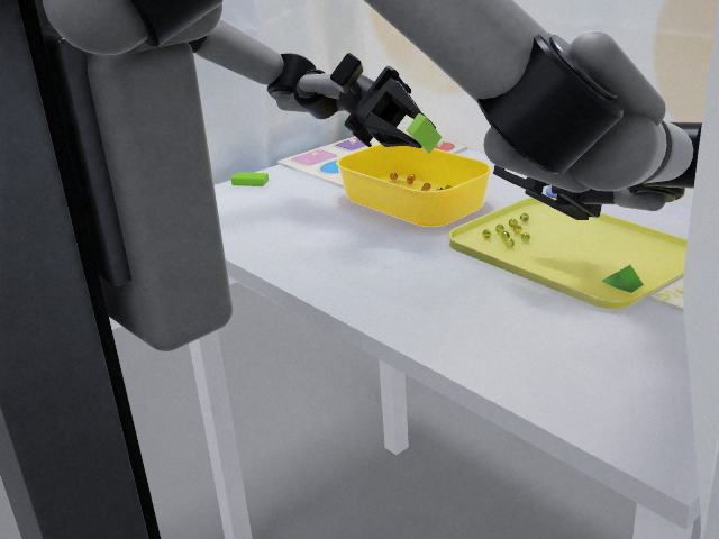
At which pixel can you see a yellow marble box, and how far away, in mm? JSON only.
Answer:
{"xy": [361, 179], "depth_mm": 1233}

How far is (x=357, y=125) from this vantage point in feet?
3.709

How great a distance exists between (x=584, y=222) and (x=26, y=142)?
77.8cm

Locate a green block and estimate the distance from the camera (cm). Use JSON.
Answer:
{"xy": [417, 130], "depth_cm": 106.2}

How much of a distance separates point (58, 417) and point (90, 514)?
12.0 cm

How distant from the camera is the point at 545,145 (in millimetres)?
557

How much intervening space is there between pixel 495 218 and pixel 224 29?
47.0 cm

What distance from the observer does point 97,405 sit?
0.766m

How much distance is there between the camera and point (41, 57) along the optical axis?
0.646 meters

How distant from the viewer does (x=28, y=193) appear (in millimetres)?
663

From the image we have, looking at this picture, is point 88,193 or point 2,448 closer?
point 88,193

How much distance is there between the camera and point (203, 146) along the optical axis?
2.377ft

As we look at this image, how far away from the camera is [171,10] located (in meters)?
0.555

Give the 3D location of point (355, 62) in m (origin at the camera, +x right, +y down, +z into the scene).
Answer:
(-0.005, -0.266, 1.048)

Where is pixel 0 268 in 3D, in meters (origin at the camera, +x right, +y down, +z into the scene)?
(-0.292, 0.000, 0.665)

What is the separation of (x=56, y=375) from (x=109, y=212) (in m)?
0.155

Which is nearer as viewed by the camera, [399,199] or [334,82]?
[334,82]

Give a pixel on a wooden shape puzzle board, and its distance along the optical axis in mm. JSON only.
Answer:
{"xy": [290, 164], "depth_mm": 1463}

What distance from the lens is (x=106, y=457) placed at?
0.791 meters

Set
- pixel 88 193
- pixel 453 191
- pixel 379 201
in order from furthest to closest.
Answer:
pixel 379 201 → pixel 453 191 → pixel 88 193
